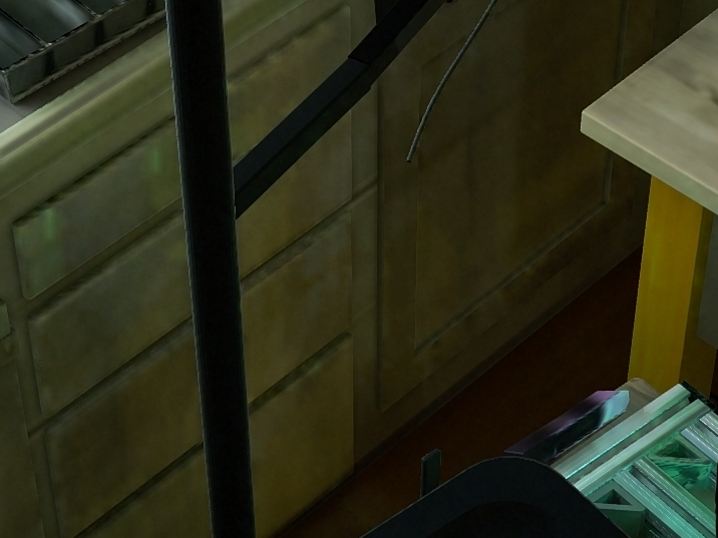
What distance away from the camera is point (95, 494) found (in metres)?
2.438

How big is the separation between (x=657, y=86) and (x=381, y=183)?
55.1cm

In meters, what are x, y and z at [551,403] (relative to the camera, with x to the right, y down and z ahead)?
(0.251, 0.176, 2.980)

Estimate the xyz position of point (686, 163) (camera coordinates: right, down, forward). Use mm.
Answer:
(287, -92, 1998)

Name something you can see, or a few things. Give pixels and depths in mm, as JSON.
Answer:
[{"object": "kitchen cabinetry", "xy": [155, 162], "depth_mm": 2210}, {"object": "dark grey caddy", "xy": [58, 1], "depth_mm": 2123}]

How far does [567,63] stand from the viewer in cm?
274.6

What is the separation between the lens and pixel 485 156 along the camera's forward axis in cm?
271.4

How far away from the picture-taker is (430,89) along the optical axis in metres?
2.540

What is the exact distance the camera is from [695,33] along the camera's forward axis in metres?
2.120

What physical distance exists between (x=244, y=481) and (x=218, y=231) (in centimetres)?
26.5

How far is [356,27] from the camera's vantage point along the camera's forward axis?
2369mm

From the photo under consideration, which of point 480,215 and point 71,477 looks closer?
point 71,477

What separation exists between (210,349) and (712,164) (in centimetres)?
61.0

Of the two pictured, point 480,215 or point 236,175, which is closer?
point 236,175

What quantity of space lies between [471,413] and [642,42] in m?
0.529

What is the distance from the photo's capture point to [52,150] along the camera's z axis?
80.42 inches

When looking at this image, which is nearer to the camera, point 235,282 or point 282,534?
point 235,282

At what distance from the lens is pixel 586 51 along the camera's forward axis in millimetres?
2766
